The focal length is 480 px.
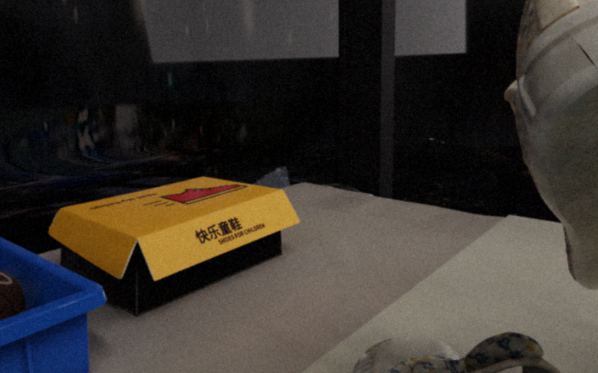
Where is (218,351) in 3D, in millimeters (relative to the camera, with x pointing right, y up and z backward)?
(-62, -126, -376)

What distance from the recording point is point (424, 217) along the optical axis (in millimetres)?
714

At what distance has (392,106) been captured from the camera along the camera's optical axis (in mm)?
1559

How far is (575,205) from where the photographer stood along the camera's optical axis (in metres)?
0.16

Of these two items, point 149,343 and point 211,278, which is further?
point 211,278

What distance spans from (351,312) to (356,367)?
131 millimetres

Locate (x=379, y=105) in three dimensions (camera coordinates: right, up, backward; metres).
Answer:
(0.254, 0.258, -1.525)

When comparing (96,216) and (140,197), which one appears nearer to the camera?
(96,216)

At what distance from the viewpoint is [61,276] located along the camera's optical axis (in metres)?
0.36

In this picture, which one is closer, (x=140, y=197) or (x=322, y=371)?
(x=322, y=371)

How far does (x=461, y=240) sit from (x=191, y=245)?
0.35 meters

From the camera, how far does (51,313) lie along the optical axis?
309 mm

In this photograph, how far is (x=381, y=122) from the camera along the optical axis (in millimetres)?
1536

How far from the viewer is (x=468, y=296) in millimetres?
459

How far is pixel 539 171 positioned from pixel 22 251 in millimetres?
412

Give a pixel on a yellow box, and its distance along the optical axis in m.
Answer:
[133,267], 0.426 m

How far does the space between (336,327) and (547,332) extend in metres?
0.17

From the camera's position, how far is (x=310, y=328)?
40.8 centimetres
